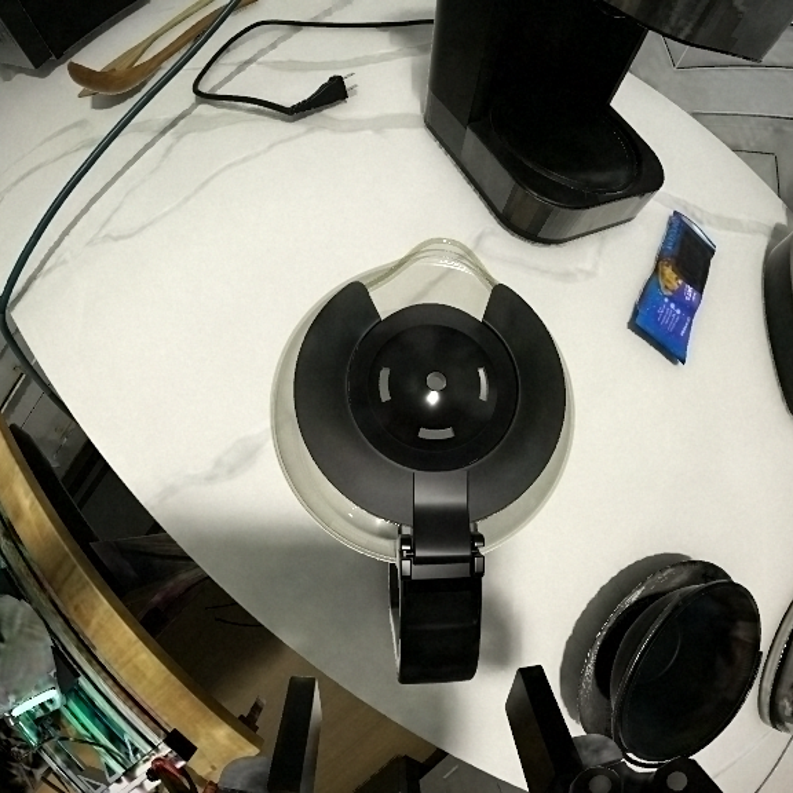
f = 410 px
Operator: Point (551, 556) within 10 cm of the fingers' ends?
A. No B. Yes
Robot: A. No
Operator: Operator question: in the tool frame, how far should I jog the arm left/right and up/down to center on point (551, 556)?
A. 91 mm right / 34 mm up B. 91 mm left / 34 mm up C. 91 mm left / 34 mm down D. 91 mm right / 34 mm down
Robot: D. 91 mm right / 34 mm down
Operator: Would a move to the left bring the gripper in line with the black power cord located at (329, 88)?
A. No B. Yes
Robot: B. Yes
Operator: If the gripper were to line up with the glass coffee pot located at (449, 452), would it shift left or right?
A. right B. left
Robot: A. right
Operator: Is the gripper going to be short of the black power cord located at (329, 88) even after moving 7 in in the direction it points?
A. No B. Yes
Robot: B. Yes
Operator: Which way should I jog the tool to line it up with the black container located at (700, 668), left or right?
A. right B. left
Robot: A. right
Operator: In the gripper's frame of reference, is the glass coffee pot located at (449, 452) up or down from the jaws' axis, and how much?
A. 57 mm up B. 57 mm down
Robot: A. 57 mm up
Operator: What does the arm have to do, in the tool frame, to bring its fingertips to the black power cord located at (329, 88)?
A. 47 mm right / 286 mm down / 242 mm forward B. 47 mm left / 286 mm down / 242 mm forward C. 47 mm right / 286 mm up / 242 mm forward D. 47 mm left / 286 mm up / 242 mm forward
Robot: D. 47 mm left / 286 mm up / 242 mm forward
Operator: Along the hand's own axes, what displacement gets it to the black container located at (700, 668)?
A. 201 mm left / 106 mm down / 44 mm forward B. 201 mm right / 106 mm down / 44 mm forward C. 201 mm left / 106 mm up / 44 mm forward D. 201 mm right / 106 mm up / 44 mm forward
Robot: B. 201 mm right / 106 mm down / 44 mm forward
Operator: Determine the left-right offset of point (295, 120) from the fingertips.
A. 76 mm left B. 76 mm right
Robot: A. 76 mm left
